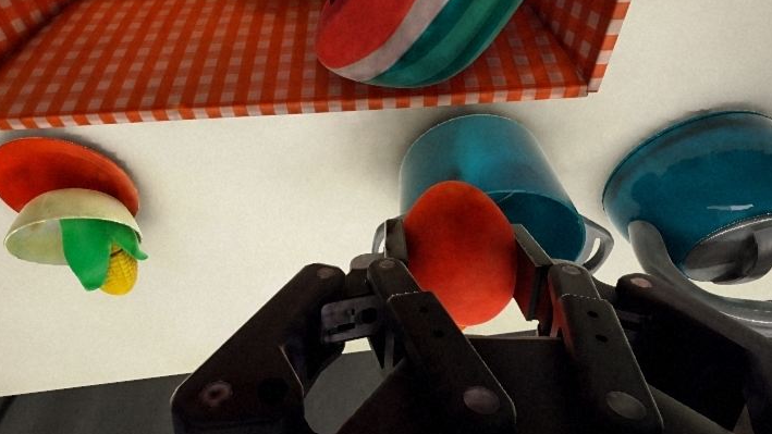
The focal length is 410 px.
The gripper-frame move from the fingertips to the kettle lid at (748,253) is 21 cm to the right, 5 cm down and 8 cm forward.
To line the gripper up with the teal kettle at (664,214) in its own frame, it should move 16 cm to the right and 3 cm down.
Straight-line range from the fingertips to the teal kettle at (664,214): 20 cm.
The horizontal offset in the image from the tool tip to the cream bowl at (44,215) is 25 cm to the left.
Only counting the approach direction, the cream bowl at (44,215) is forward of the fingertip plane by 9 cm.
